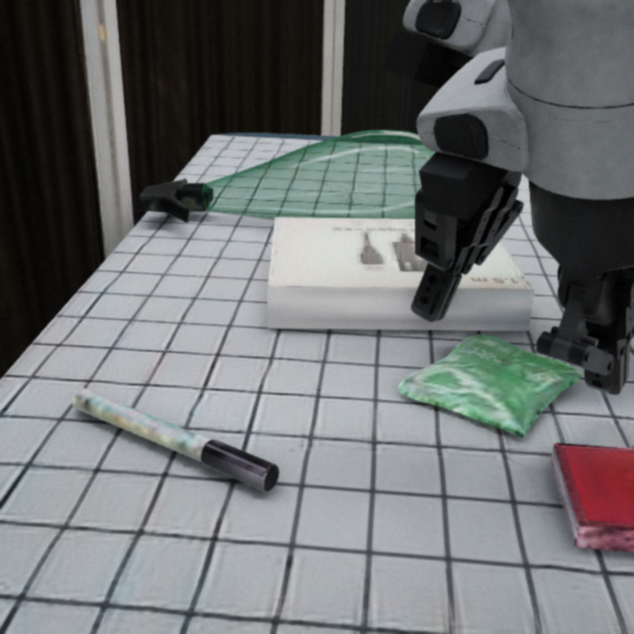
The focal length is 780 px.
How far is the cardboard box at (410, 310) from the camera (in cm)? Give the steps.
Real size ≈ 20.1 cm
Edge pixels: (267, 309), (530, 312)
Apparent size = √((530 - 267)² + (312 - 309)²) = 263 px
Distance = focal length · real size / apparent size = 780 · 20.1 / 263 = 59.6 cm
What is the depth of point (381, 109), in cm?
161.9
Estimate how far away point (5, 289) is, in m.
1.183
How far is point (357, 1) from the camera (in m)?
1.488
